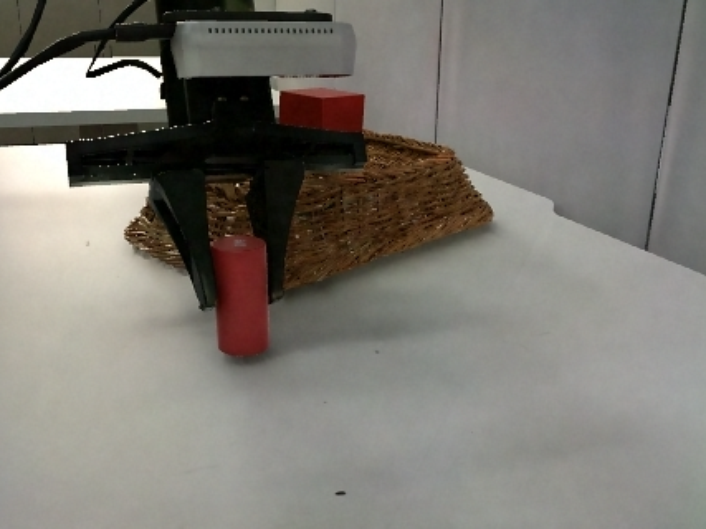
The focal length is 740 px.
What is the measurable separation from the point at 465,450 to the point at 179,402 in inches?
5.48

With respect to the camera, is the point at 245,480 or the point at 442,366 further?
the point at 442,366

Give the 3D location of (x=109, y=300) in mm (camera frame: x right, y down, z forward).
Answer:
(-160, 23, 487)

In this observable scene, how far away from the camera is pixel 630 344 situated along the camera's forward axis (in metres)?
0.438

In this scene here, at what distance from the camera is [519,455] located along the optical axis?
1.069ft

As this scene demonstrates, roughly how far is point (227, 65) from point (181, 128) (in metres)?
0.061

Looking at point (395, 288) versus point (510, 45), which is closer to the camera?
point (395, 288)

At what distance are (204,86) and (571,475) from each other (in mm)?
258

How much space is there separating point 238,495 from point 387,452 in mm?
69

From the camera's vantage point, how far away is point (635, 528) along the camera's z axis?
0.282 metres

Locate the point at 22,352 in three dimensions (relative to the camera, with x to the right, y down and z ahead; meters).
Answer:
(-0.183, 0.049, 0.410)

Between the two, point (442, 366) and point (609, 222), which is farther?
point (609, 222)

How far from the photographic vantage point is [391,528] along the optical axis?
278mm

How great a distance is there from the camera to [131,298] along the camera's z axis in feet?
1.608

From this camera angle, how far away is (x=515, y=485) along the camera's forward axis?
0.305 m

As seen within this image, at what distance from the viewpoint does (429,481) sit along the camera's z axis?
0.306m

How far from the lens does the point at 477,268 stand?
0.562 meters
